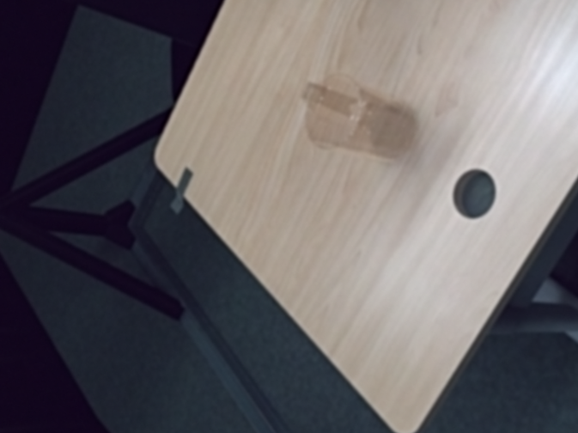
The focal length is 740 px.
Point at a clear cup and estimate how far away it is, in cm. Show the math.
Position in the image: (349, 131)
Edge pixels: (306, 104), (418, 133)
Size in pixels = sqrt((418 - 306)^2 + (133 - 104)^2) = 116 px
Real size: about 12.1 cm
Depth = focal length * real size / size in pixels = 740 * 12.1 / 116 = 77.2 cm
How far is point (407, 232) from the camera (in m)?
0.784
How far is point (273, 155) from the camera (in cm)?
93.2
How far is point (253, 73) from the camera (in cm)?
97.8
